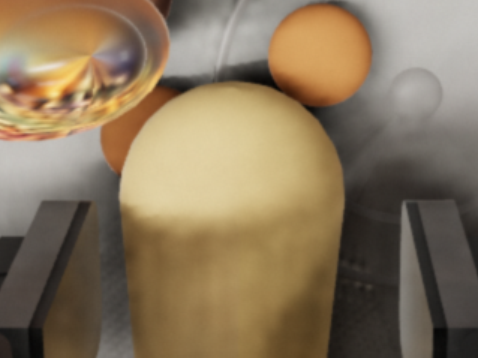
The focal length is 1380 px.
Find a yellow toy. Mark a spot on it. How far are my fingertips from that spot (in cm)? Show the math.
Where the fingertips would meet: pixel (248, 282), depth ≈ 18.4 cm
Yellow toy: pixel (239, 229), depth ≈ 17.4 cm
Forward = object depth - fingertip depth = 17.4 - 18.4 = -1.0 cm
Right of the fingertips ≈ -0.1 cm
Down from the fingertips ≈ -0.8 cm
Total distance = sqrt(forward^2 + right^2 + down^2) = sqrt((-1.0)^2 + (-0.1)^2 + (-0.8)^2) = 1.3 cm
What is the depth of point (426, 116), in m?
0.205
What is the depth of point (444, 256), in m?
0.166
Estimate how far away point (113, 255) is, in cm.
20.4
